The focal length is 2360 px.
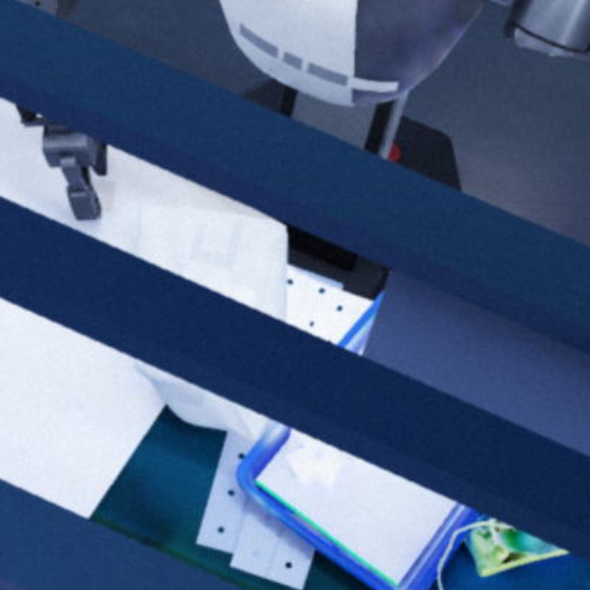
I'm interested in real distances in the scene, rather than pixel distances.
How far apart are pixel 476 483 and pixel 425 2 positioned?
78.2 centimetres

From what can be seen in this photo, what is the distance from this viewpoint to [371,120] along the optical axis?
3023 mm

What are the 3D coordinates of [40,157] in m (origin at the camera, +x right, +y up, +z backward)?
(-0.315, 0.170, -2.913)

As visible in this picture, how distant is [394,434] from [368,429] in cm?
2.0

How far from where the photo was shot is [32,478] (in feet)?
8.905

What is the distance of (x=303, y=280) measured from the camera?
2.881m

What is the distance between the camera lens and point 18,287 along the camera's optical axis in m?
1.774

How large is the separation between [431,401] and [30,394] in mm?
1082

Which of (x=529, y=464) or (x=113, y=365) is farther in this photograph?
(x=113, y=365)

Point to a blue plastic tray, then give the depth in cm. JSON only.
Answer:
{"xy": [422, 581], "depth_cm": 268.2}

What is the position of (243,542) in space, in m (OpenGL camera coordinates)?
(-0.059, -0.285, -2.711)

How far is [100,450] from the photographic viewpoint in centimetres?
274.1

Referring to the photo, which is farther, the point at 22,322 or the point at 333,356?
the point at 22,322

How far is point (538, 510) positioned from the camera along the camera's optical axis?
173.3 centimetres

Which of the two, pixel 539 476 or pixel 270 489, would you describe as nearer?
pixel 539 476

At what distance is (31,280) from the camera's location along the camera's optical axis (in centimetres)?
176.8

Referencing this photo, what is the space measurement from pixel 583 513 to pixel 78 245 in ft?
1.404

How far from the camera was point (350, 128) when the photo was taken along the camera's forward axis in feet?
10.025
